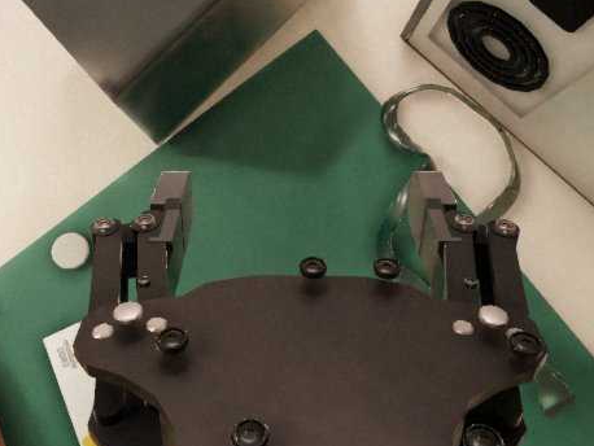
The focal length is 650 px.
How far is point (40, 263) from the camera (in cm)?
36.1
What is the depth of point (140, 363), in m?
0.118
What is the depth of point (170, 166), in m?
0.379
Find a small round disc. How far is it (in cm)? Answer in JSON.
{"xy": [68, 249], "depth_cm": 35.9}
